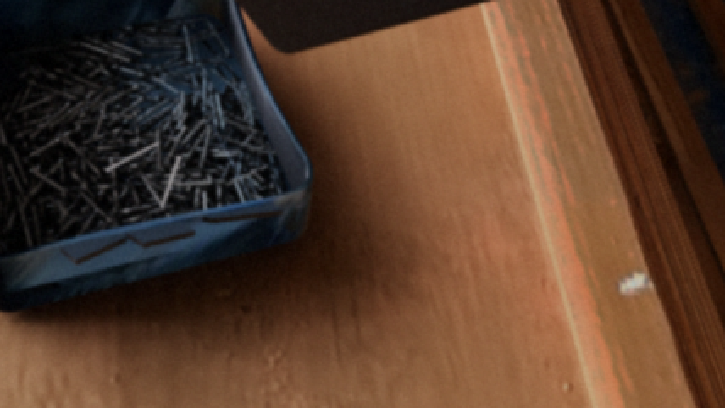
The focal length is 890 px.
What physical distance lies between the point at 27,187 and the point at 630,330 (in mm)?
206

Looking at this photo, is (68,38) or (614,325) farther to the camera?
(68,38)

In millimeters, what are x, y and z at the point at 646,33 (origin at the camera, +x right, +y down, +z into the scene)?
(258, -155, 819)

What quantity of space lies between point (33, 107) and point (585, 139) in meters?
0.204

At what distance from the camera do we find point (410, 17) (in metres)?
0.082

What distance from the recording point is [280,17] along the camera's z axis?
0.095 meters

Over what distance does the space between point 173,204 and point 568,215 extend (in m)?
0.141

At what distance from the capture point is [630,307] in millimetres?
309

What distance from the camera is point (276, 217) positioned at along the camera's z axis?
28.2 centimetres

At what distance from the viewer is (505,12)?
377 mm

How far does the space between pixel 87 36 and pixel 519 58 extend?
0.169 m

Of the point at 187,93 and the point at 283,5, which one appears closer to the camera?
the point at 283,5

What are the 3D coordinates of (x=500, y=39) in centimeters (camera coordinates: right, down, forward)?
(5.6, -6.7, 36.8)

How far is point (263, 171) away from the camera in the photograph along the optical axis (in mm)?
310

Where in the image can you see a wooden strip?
(719, 11)

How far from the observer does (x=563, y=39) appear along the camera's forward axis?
0.374 metres

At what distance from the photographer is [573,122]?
350mm
